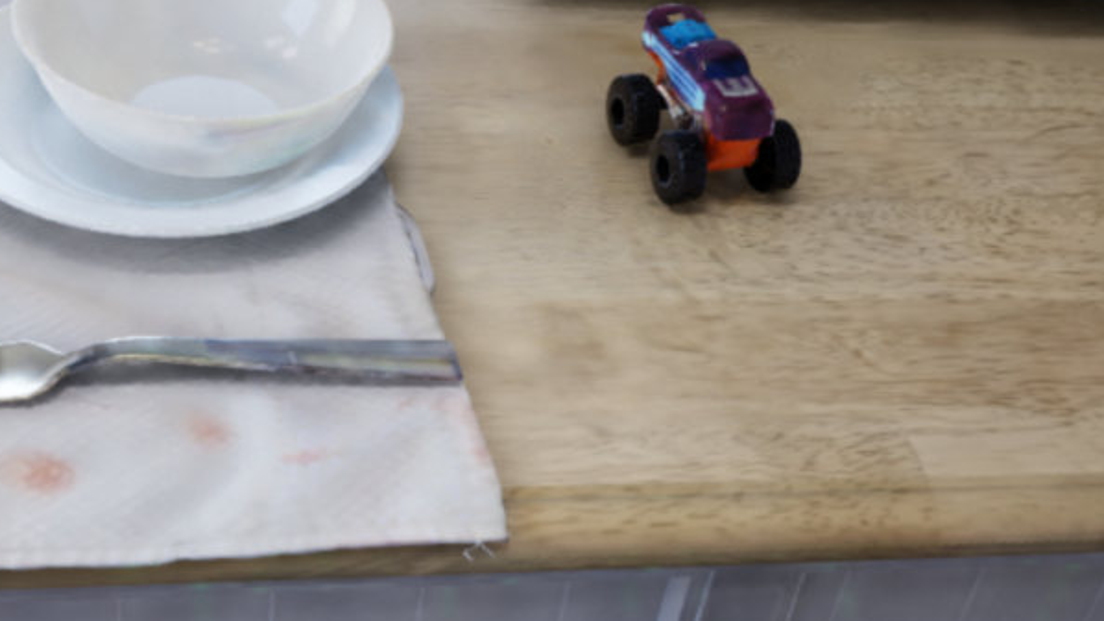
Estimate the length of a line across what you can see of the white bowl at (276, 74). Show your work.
Actual size ≈ 13.1 cm
Opposite edges: (20, 49), (391, 49)
Size in pixels = 391 - 20 = 371 px
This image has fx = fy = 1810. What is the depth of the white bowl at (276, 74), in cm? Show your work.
Distance from the camera = focal length × actual size / size in pixels = 1810 × 13.1 / 371 = 63.9 cm
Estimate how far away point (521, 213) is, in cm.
66.6
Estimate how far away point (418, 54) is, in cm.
74.4
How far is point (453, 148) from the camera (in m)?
0.694
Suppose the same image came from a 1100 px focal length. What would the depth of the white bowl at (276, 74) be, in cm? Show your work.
Distance from the camera = focal length × actual size / size in pixels = 1100 × 13.1 / 371 = 38.8 cm
